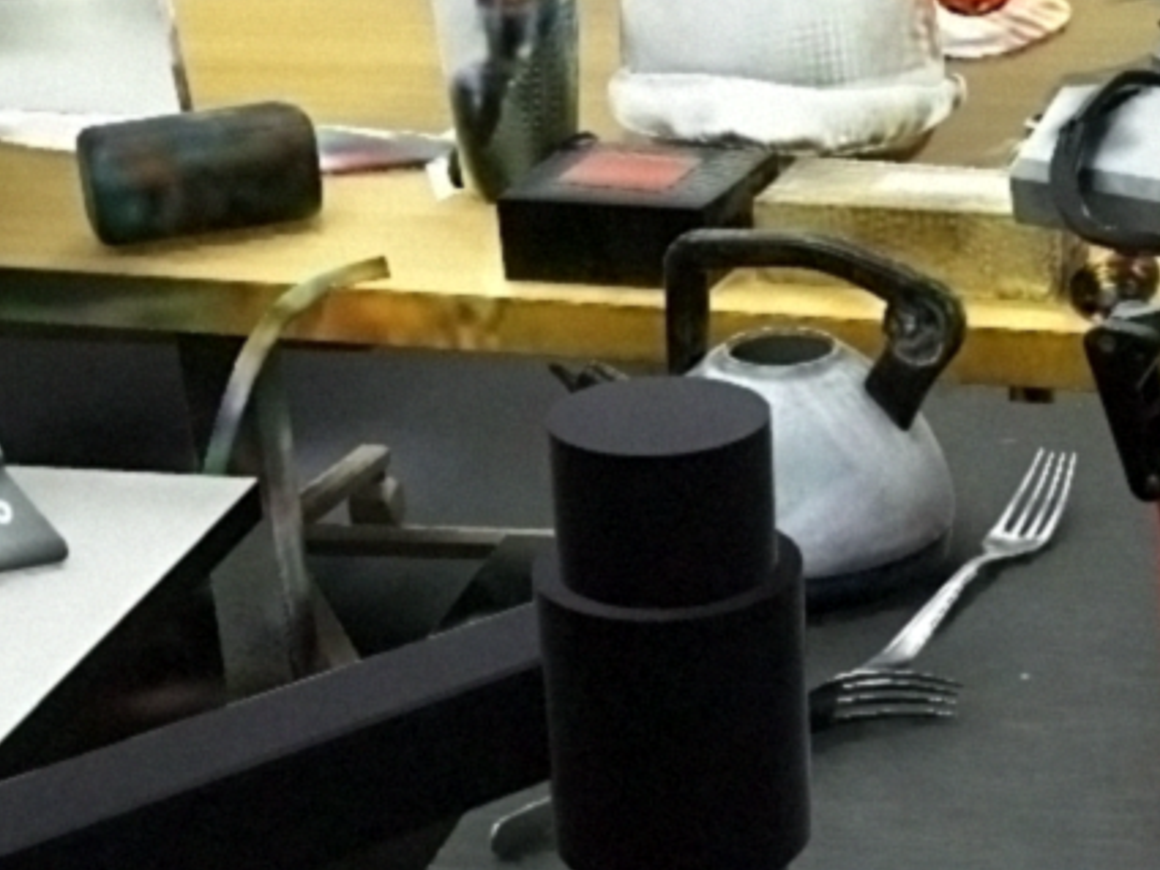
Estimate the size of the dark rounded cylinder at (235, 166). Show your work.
Real span ≈ 12.4 cm
Edges: (82, 189), (318, 155)
Apparent span = √((318 - 82)² + (189 - 155)²) = 238 px
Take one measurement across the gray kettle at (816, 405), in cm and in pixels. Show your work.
Real span ≈ 15.1 cm
Edges: (816, 231), (816, 612)
Apparent span = 612 - 231 = 381 px
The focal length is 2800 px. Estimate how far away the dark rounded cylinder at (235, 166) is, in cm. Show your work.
Distance = focal length · real span / apparent span = 2800 · 12.4 / 238 = 145.9 cm
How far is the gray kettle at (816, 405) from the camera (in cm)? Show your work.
Distance = focal length · real span / apparent span = 2800 · 15.1 / 381 = 111.0 cm
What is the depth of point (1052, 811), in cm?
98.2
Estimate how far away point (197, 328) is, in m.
1.460
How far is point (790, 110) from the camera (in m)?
1.471
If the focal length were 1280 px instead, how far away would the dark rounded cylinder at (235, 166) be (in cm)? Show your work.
Distance = focal length · real span / apparent span = 1280 · 12.4 / 238 = 66.7 cm
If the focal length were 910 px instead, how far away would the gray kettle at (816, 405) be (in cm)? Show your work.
Distance = focal length · real span / apparent span = 910 · 15.1 / 381 = 36.1 cm
